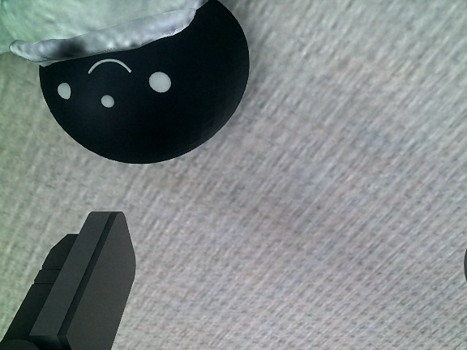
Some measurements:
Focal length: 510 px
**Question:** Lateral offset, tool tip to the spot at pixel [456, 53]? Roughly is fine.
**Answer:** 0.08 meters to the right

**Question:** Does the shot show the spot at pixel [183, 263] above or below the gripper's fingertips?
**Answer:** below

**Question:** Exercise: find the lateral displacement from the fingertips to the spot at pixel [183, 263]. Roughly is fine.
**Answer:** 0.07 meters to the left

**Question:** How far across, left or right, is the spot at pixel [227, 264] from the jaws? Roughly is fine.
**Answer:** 0.04 meters to the left

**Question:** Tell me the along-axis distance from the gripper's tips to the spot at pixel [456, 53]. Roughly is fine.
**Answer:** 0.14 meters

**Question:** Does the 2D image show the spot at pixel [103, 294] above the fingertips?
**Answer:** no

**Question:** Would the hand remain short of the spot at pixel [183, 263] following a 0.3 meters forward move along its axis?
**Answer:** no

